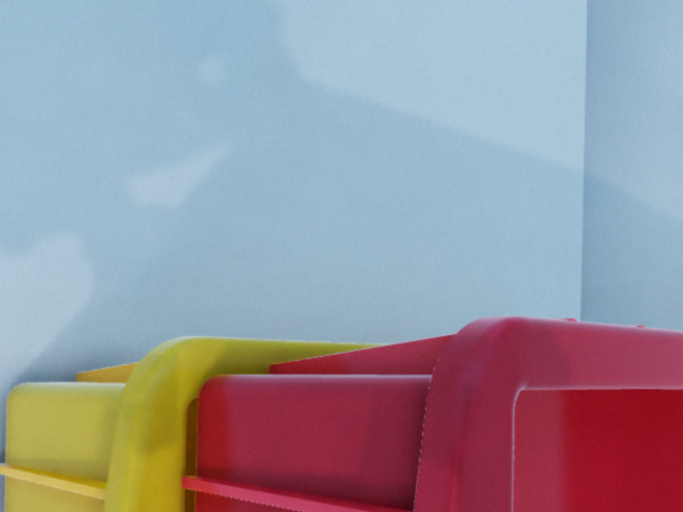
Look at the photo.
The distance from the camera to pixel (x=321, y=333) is 31.1 centimetres.
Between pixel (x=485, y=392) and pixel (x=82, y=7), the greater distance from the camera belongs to pixel (x=82, y=7).
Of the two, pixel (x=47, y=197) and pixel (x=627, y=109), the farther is pixel (x=627, y=109).
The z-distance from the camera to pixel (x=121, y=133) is 26.7 centimetres.
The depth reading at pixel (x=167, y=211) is 27.5 centimetres.
